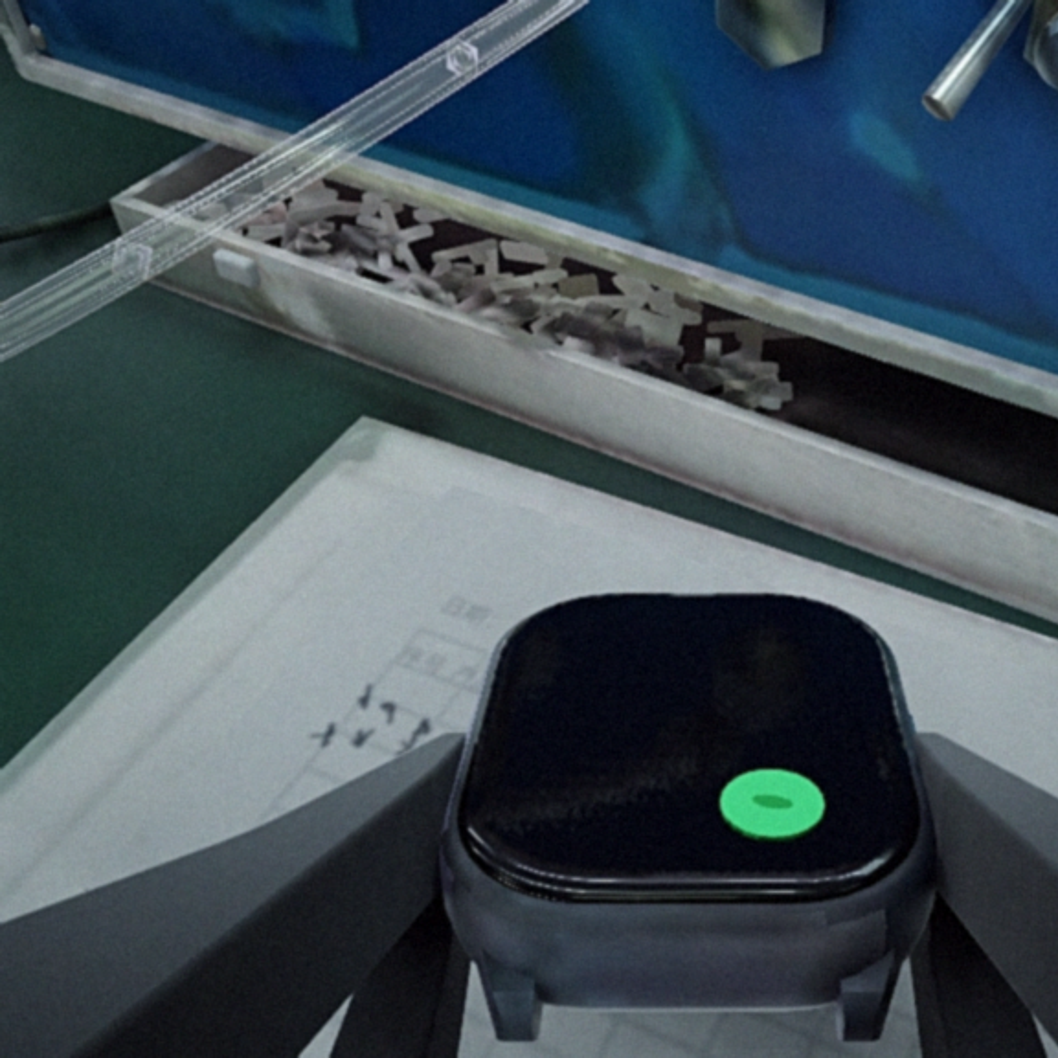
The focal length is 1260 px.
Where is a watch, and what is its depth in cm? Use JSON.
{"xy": [673, 860], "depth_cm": 9.0}
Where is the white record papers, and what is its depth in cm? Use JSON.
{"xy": [94, 798], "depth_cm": 16.7}
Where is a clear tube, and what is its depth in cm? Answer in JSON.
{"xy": [366, 109], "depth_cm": 11.7}
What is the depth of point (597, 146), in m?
0.186
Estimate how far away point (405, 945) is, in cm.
9.8
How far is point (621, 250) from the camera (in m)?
0.193
